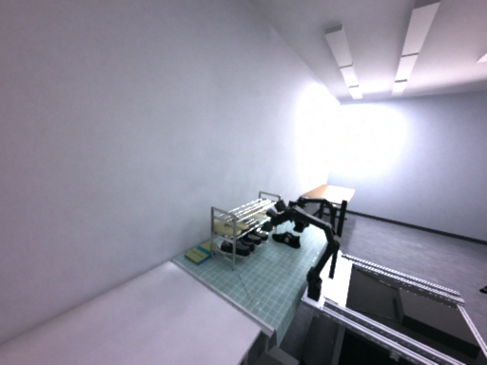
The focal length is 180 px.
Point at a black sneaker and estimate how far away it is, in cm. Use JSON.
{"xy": [286, 240], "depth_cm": 158.3}
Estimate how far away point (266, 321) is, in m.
0.89
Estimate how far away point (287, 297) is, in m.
1.04
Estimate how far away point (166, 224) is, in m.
1.23
